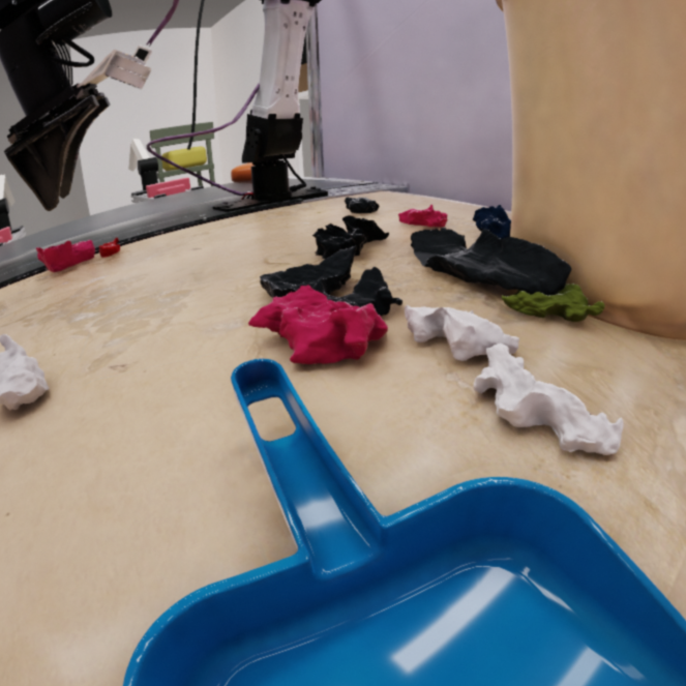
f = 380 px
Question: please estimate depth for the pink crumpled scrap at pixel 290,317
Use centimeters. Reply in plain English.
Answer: Depth: 18.0 centimetres.

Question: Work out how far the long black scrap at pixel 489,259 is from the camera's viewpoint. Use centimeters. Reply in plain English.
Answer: About 26.0 centimetres.

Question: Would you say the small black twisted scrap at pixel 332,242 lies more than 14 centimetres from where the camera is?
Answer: Yes.

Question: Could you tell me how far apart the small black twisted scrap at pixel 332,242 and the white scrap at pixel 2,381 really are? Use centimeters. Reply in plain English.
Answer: About 26.1 centimetres, straight-line.

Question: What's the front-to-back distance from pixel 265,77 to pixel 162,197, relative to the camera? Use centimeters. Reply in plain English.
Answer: Estimated 42.5 centimetres.

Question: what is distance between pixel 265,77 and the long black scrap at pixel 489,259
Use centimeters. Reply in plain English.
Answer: My estimate is 45.9 centimetres.

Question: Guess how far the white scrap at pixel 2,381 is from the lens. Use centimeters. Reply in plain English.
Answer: Estimated at 13.9 centimetres.

